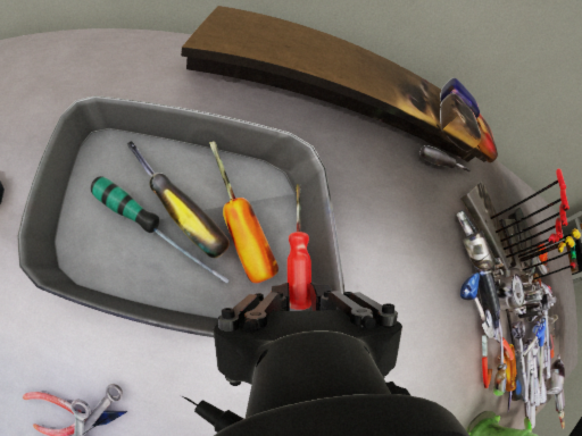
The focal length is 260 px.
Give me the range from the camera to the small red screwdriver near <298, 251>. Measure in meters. 0.219 m.
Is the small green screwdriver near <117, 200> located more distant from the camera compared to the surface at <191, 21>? No.
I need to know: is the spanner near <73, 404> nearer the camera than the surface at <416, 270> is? Yes.
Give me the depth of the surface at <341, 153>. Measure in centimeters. 39.5 cm.
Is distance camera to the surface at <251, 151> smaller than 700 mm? Yes.
